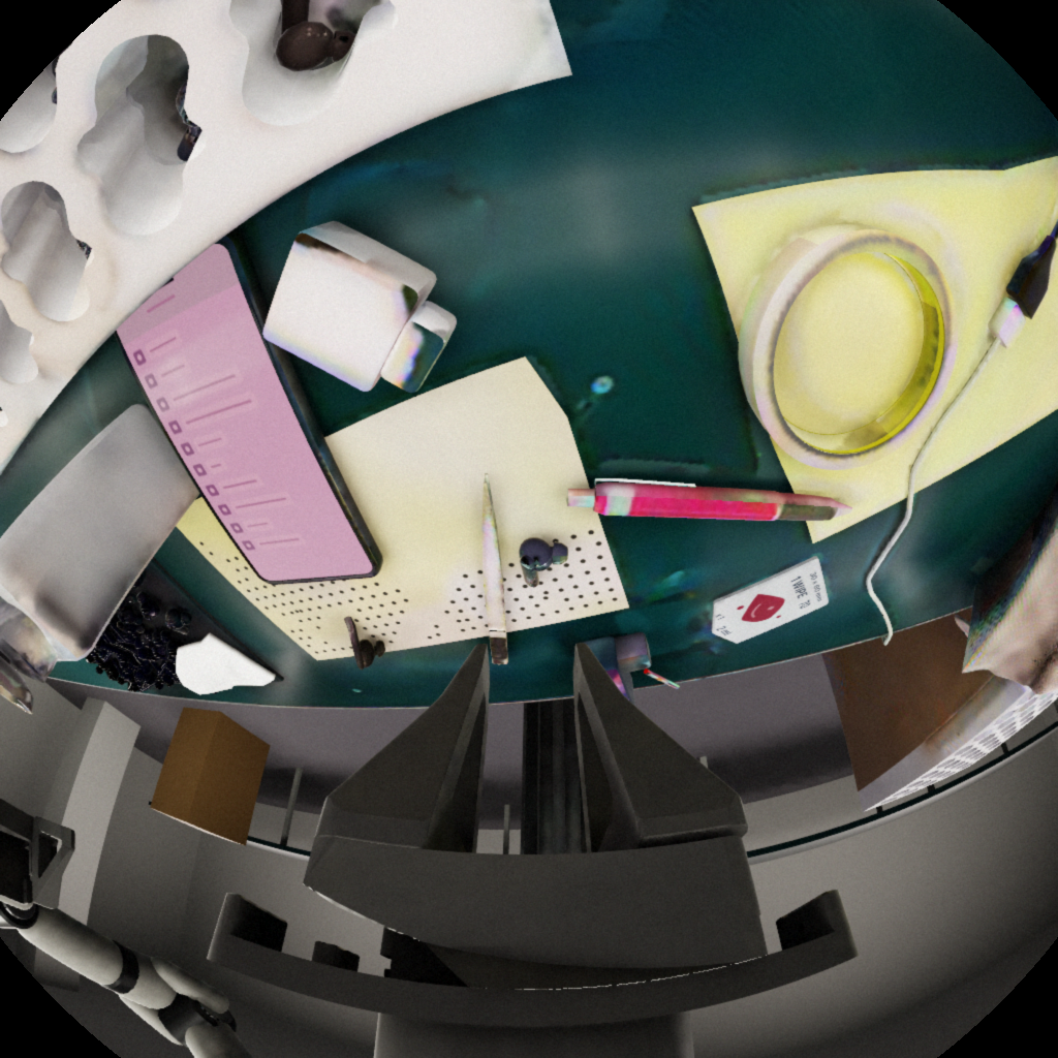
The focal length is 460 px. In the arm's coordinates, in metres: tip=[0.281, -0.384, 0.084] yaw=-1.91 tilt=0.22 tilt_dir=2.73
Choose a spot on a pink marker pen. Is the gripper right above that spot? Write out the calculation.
Pink marker pen: at (652, 505)
Going straight down, the gripper lands at: (533, 507)
Error right in the image: about 0.046 m
Error up in the image: about 0.011 m
Image right, in the arm's axes = (cos(yaw), sin(yaw)) = (cos(-1.91), sin(-1.91)) = (-0.333, -0.943)
Image up, in the arm's axes = (-sin(yaw), cos(yaw)) = (0.943, -0.333)
Move = error right * image right + error up * image up = 0.046 * (-0.333, -0.943) + 0.011 * (0.943, -0.333) = (-0.005, -0.047) m
Target = tip + move = (0.281, -0.384) + (-0.005, -0.047) = (0.276, -0.431) m
Distance to move = sqrt((-0.005)^2 + (-0.047)^2) = 0.047 m
Lined up (within 0.02 m)? 0.047 >= 0.02, so no
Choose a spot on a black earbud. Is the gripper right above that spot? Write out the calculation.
Black earbud: at (534, 558)
Going straight down, the gripper lands at: (533, 507)
Error right in the image: about 0.002 m
Error up in the image: about -0.016 m
Image right, in the arm's axes = (cos(yaw), sin(yaw)) = (cos(-1.91), sin(-1.91)) = (-0.333, -0.943)
Image up, in the arm's axes = (-sin(yaw), cos(yaw)) = (0.943, -0.333)
Move = error right * image right + error up * image up = 0.002 * (-0.333, -0.943) + (-0.016) * (0.943, -0.333) = (-0.016, 0.003) m
Target = tip + move = (0.281, -0.384) + (-0.016, 0.003) = (0.265, -0.381) m
Distance to move = sqrt((-0.016)^2 + 0.003^2) = 0.016 m
Lined up (within 0.02 m)? 0.016 < 0.02, so yes
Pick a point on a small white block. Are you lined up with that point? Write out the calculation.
Small white block: at (372, 294)
Going straight down, the gripper lands at: (533, 507)
Error right in the image: about -0.043 m
Error up in the image: about 0.095 m
Image right, in the arm's axes = (cos(yaw), sin(yaw)) = (cos(-1.91), sin(-1.91)) = (-0.333, -0.943)
Image up, in the arm's axes = (-sin(yaw), cos(yaw)) = (0.943, -0.333)
Move = error right * image right + error up * image up = -0.043 * (-0.333, -0.943) + 0.095 * (0.943, -0.333) = (0.104, 0.009) m
Target = tip + move = (0.281, -0.384) + (0.104, 0.009) = (0.385, -0.375) m
Distance to move = sqrt(0.104^2 + 0.009^2) = 0.104 m
Lined up (within 0.02 m)? 0.104 >= 0.02, so no
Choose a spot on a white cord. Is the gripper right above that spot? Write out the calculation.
White cord: at (1006, 322)
Going straight down, the gripper lands at: (533, 507)
Error right in the image: about 0.198 m
Error up in the image: about 0.116 m
Image right, in the arm's axes = (cos(yaw), sin(yaw)) = (cos(-1.91), sin(-1.91)) = (-0.333, -0.943)
Image up, in the arm's axes = (-sin(yaw), cos(yaw)) = (0.943, -0.333)
Move = error right * image right + error up * image up = 0.198 * (-0.333, -0.943) + 0.116 * (0.943, -0.333) = (0.043, -0.225) m
Target = tip + move = (0.281, -0.384) + (0.043, -0.225) = (0.324, -0.609) m
Distance to move = sqrt(0.043^2 + (-0.225)^2) = 0.229 m
Lined up (within 0.02 m)? 0.229 >= 0.02, so no
